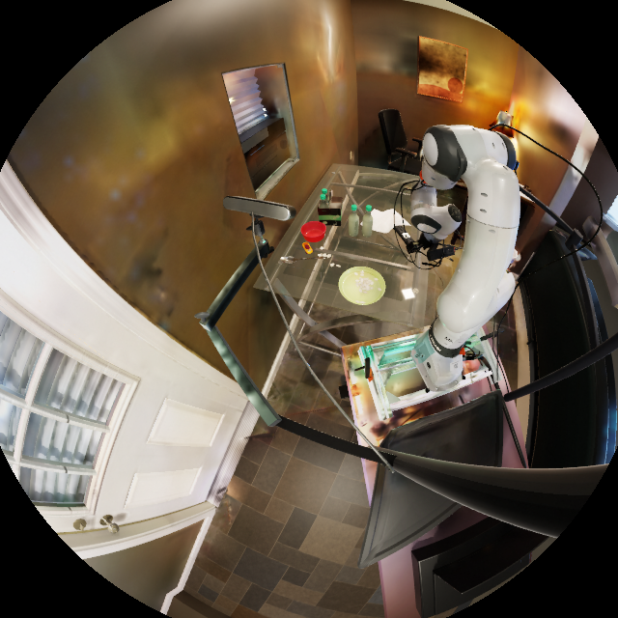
Tell me the distance from the viewpoint to the cardboard bottle carrier seen at (x=327, y=217).
108.2 centimeters

I'd like the distance from the camera to the office chair seen at (x=393, y=135).
187.6 centimeters

Which has the larger distance to the camera, the spot at pixel (x=440, y=232) or the red bowl seen at (x=309, y=233)?
The red bowl seen at (x=309, y=233)

